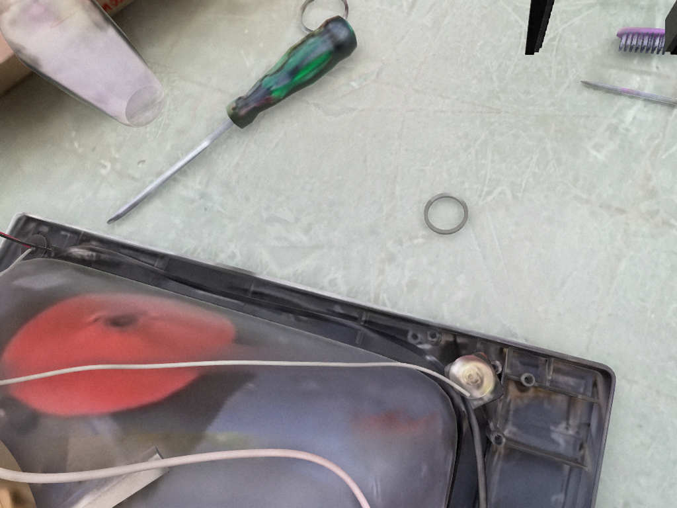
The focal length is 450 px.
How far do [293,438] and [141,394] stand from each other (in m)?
0.06

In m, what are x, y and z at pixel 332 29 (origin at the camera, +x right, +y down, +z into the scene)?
(-0.005, -0.171, 0.341)

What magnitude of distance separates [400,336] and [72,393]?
0.18 m

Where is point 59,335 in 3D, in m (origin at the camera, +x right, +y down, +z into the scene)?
(-0.126, 0.037, 0.201)

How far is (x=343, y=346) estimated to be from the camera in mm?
225

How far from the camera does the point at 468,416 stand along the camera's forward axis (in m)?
0.22

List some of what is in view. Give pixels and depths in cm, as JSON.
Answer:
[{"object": "purple toothbrush", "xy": [625, 31], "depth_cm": 30.7}, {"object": "grey ring", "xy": [438, 196], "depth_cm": 31.4}, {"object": "green handled screwdriver", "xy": [313, 63], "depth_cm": 34.5}, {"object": "thin pink handled screwdriver", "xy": [607, 87], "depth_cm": 30.7}, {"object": "translucent plastic bottle", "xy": [63, 31], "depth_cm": 29.3}]

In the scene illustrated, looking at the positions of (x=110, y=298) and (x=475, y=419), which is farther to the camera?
(x=110, y=298)

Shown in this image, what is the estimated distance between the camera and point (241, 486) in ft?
0.52

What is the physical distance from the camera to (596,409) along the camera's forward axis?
24.3cm

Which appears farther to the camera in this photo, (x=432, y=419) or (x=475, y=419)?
(x=475, y=419)

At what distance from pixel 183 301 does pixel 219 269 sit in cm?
7.2

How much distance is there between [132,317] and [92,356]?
3.5 cm

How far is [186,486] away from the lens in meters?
0.15

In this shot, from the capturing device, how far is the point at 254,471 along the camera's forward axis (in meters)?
0.16

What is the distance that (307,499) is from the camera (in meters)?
0.16

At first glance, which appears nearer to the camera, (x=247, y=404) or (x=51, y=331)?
(x=247, y=404)

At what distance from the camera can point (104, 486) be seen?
0.15 metres
